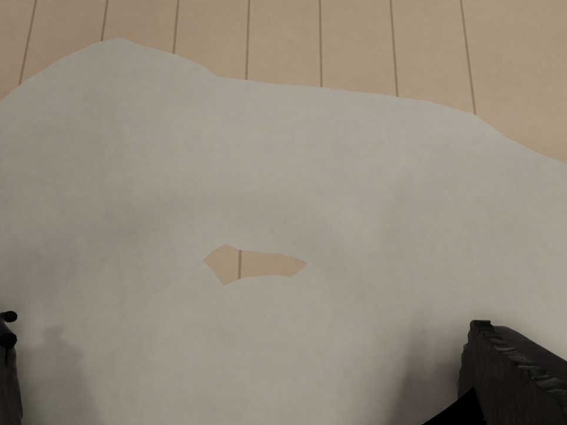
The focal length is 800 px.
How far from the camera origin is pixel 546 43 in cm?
14.2

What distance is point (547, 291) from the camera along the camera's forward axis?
0.120 meters

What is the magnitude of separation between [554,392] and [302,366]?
0.044 m

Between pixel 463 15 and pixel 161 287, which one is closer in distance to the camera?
pixel 161 287

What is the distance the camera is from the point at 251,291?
0.118 metres

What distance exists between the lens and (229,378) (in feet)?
0.368

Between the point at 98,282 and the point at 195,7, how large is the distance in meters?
0.055

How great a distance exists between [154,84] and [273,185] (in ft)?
0.092

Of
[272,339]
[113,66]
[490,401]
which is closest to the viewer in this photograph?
[490,401]

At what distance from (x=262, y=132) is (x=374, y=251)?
0.090 ft

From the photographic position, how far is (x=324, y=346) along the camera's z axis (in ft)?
0.377

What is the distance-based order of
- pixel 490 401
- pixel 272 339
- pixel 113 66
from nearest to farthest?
pixel 490 401 < pixel 272 339 < pixel 113 66

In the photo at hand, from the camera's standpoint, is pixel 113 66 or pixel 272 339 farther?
pixel 113 66

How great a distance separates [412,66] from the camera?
5.46 inches

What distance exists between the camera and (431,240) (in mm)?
123

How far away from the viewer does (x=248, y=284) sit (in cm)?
11.9

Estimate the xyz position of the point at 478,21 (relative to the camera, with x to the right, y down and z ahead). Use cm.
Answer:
(3.5, -3.4, 14.4)

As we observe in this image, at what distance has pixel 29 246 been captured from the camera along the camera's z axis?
0.394ft

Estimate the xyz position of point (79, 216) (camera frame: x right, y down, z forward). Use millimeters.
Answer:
(-32, 1, 123)

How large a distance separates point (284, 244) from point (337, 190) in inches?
0.50

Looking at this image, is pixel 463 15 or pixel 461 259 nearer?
pixel 461 259

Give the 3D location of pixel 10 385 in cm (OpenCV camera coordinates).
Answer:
(-3.6, 2.3, 10.4)

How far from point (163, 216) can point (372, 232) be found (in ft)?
0.106
